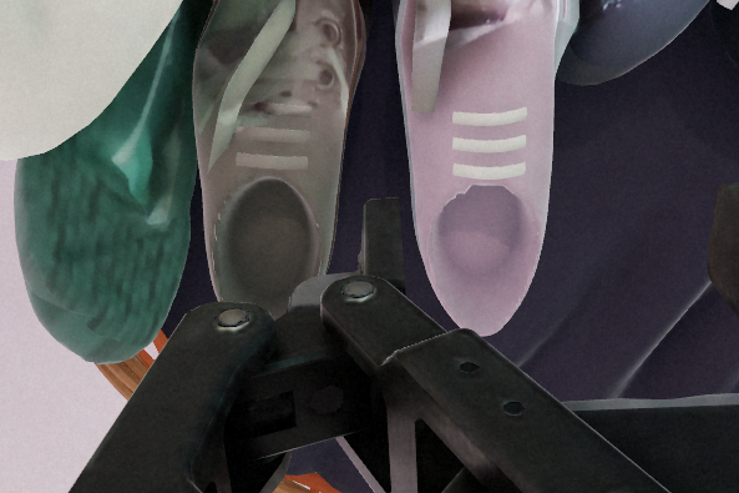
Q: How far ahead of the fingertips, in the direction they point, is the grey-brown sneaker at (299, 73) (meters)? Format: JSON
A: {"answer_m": 0.094}
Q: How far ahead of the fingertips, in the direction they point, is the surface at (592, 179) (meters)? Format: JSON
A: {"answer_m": 0.182}
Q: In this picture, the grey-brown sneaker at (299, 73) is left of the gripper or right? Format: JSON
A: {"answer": "left"}
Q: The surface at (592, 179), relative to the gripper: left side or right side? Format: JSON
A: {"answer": "right"}
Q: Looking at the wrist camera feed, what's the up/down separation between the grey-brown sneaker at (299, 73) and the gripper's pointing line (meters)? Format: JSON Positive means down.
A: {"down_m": -0.008}
